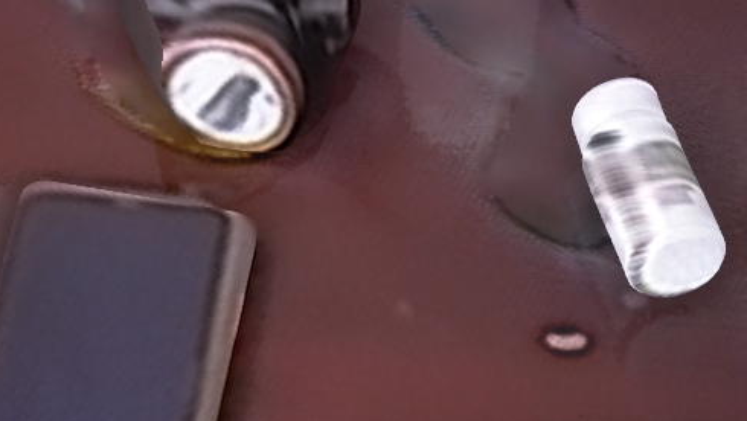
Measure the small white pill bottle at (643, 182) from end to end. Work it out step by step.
Actual span: about 5.8 cm
Edge pixels: (615, 115), (689, 291)
Span in the image = sqrt((689 - 615)^2 + (291 - 115)^2) = 191 px
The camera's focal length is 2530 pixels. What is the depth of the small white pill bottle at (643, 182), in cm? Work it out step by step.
Depth = focal length * actual span / span in the image = 2530 * 5.8 / 191 = 76.8 cm
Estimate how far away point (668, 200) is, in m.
0.741
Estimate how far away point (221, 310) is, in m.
0.747
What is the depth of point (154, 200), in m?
0.775
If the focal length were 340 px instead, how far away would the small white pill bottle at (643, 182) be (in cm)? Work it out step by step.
Depth = focal length * actual span / span in the image = 340 * 5.8 / 191 = 10.3 cm
